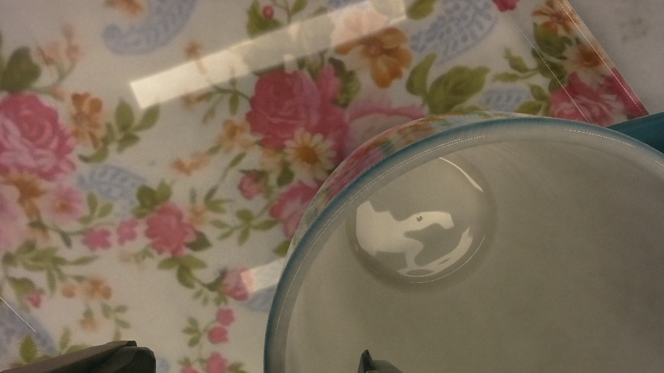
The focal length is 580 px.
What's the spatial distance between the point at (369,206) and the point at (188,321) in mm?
77
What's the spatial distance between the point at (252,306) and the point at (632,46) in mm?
155
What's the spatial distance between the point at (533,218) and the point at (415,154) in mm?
91
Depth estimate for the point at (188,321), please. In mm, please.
204
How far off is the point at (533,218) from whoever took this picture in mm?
166
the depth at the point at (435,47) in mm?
186
